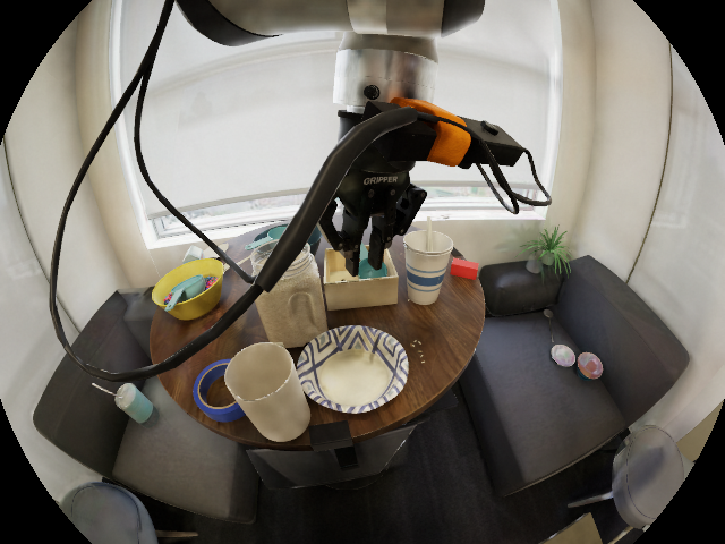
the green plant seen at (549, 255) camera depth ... 136 centimeters.
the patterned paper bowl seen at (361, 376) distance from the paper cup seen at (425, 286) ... 19 centimeters.
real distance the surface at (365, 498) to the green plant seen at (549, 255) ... 170 centimeters.
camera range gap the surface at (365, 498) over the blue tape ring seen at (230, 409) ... 65 centimeters.
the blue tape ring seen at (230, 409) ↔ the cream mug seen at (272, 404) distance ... 11 centimeters.
